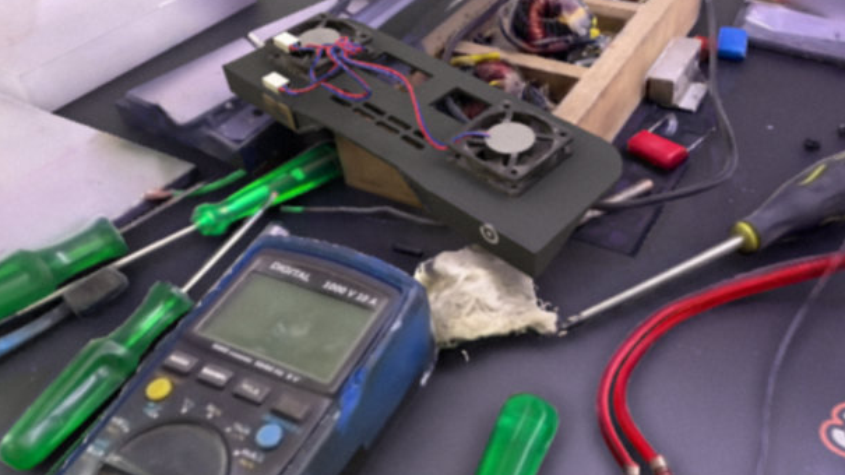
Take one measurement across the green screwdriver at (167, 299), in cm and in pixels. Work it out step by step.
Real span ≈ 16.0 cm
Endpoints: (5, 462), (272, 195)
Apparent span = √((272 - 5)² + (462 - 195)²) = 378 px
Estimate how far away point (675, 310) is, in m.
0.31
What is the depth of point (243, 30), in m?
0.53
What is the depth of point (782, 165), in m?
0.38
